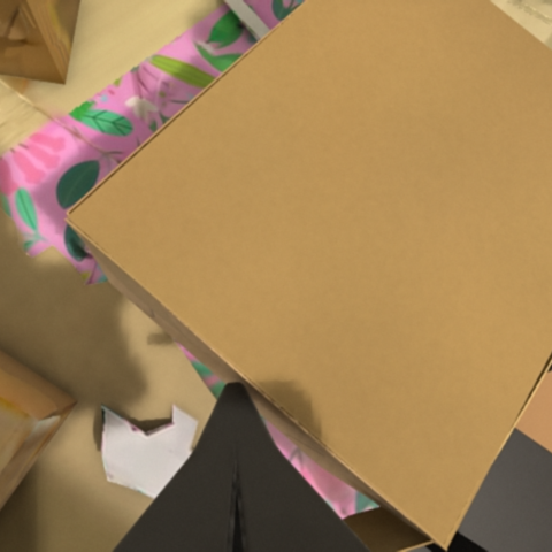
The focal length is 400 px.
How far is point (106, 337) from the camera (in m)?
0.23
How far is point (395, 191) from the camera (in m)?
0.11
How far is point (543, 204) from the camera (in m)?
0.11
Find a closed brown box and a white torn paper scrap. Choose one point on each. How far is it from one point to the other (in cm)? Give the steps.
Closed brown box: pixel (323, 277), depth ≈ 9.7 cm
White torn paper scrap: pixel (159, 450), depth ≈ 21.1 cm
Difference across the image ≈ 11.1 cm
Depth difference = 21.1 - 9.7 = 11.4 cm
Distance = sqrt(difference across the image^2 + depth difference^2) = sqrt(11.1^2 + 11.4^2) = 15.9 cm
